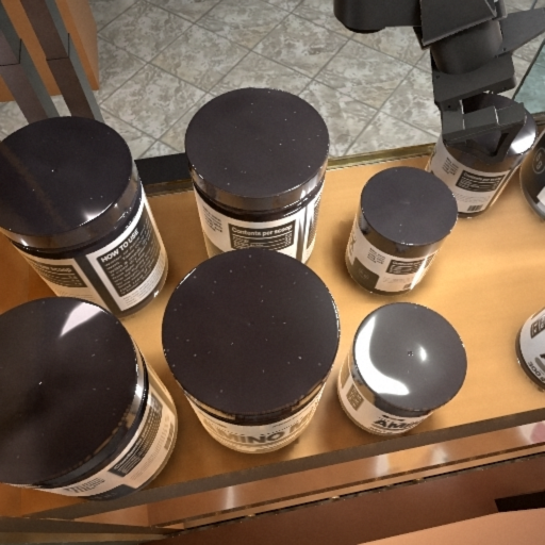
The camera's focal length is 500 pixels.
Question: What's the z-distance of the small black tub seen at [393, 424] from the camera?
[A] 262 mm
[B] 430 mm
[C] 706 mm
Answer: B

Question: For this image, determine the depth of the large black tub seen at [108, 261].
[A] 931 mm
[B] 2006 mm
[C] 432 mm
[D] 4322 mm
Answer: C

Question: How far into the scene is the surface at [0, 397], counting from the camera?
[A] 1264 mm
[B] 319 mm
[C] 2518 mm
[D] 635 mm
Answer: B

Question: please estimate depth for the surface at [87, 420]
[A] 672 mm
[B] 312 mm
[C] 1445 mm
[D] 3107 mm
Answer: B

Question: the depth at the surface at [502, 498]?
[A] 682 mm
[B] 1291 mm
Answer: B

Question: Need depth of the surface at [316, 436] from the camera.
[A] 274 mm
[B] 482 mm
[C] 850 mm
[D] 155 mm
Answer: B

